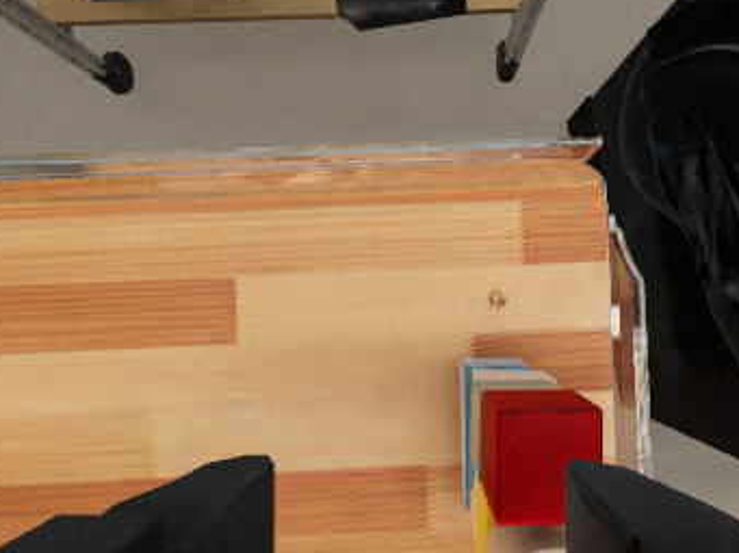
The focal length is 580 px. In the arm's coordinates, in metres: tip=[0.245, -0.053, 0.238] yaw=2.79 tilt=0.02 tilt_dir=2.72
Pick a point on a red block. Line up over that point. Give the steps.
Red block: pixel (564, 423)
Where the gripper would land: (422, 382)
Error right in the image ≈ 0.038 m
Error up in the image ≈ 0.007 m, after correcting for the viewing angle (in raw pixels, the point is below the landing spot)
Image right, in the arm's axes = (cos(yaw), sin(yaw)) = (cos(2.79), sin(2.79)) = (-0.939, 0.344)
Image up, in the arm's axes = (-sin(yaw), cos(yaw)) = (-0.344, -0.939)
Move = error right * image right + error up * image up = 0.038 * (-0.939, 0.344) + 0.007 * (-0.344, -0.939) = (-0.038, 0.006) m
Target = tip + move = (0.245, -0.053) + (-0.038, 0.006) = (0.207, -0.047) m
Length of the move = sqrt((-0.038)^2 + 0.006^2) = 0.038 m
Already lined up (within 0.02 m)? 0.038 >= 0.02, so no
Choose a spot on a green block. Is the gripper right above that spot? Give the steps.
Green block: pixel (480, 432)
Where the gripper would land: (422, 382)
Error right in the image ≈ 0.018 m
Error up in the image ≈ -0.002 m
Image right, in the arm's axes = (cos(yaw), sin(yaw)) = (cos(2.79), sin(2.79)) = (-0.939, 0.344)
Image up, in the arm's axes = (-sin(yaw), cos(yaw)) = (-0.344, -0.939)
Move = error right * image right + error up * image up = 0.018 * (-0.939, 0.344) + (-0.002) * (-0.344, -0.939) = (-0.016, 0.008) m
Target = tip + move = (0.245, -0.053) + (-0.016, 0.008) = (0.229, -0.045) m
Length of the move = sqrt((-0.016)^2 + 0.008^2) = 0.018 m
Lined up (within 0.02 m)? 0.018 < 0.02, so yes
